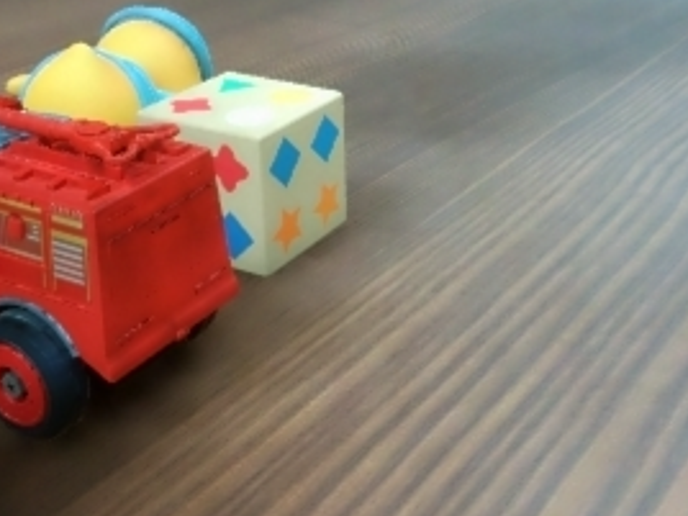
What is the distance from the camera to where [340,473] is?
0.273 m

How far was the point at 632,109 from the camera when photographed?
0.497 m

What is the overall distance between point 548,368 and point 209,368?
96 mm

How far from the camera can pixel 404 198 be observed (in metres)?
0.415

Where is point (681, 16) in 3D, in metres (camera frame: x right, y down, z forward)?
(0.204, -0.146, 0.641)

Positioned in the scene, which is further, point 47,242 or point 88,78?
point 88,78

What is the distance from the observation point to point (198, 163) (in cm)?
28.2

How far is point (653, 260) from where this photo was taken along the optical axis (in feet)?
1.196

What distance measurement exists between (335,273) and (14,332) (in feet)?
0.390

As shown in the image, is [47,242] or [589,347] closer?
[47,242]

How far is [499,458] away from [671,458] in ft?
0.141

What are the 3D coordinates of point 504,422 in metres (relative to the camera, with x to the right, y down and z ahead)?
(0.042, 0.043, 0.288)

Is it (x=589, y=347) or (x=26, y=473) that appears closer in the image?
(x=26, y=473)

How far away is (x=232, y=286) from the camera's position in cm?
30.3

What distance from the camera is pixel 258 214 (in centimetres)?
35.1

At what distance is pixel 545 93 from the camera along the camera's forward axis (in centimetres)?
51.9

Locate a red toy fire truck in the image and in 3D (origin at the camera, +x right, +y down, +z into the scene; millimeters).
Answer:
(24, 214), at (-75, -11, 266)
